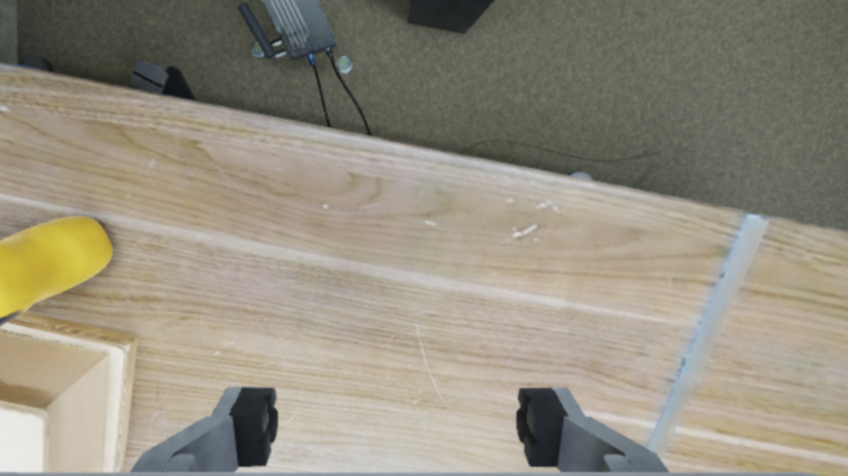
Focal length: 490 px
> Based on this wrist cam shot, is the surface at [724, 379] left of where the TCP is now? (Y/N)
N
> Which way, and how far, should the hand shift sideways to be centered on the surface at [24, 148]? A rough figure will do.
left: 31 cm
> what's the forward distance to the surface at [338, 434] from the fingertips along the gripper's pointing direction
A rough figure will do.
27 cm
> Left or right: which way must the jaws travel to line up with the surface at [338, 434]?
left
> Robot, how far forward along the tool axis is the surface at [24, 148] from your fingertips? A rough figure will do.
29 cm
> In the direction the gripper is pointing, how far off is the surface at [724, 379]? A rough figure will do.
27 cm
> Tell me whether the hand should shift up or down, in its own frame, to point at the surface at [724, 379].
down
